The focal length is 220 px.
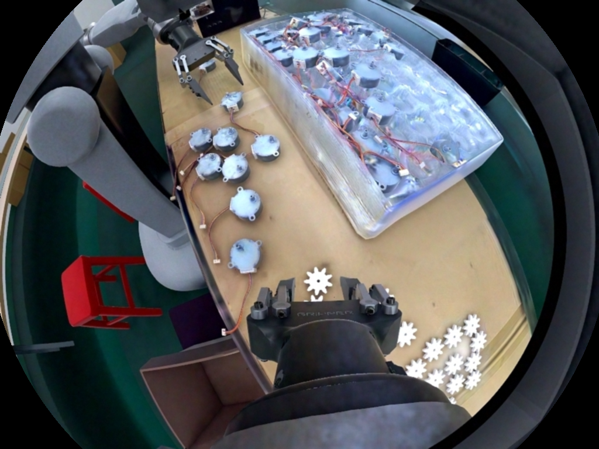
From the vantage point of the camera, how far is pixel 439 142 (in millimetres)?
196

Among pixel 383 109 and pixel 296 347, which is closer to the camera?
pixel 296 347

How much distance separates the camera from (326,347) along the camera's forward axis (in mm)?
67

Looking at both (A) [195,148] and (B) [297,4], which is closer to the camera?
(A) [195,148]

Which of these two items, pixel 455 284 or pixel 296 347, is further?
pixel 455 284

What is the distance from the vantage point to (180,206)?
0.283 m

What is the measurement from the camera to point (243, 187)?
284mm

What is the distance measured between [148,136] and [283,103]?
160.7cm

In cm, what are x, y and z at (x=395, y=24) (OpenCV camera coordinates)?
(30.5, -63.8, 42.4)

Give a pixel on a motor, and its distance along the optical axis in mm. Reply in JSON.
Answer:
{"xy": [365, 76], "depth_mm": 216}

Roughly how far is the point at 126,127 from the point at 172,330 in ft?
3.403

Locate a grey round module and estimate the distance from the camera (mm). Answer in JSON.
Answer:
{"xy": [236, 165], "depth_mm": 274}

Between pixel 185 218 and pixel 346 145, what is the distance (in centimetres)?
23.4

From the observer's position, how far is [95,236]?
1.098 meters

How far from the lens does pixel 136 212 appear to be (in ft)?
1.535

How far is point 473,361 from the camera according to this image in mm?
192

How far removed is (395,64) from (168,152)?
41.2cm

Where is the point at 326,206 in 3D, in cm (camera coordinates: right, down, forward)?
(3.4, -2.3, 27.1)

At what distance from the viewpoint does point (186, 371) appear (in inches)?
17.44
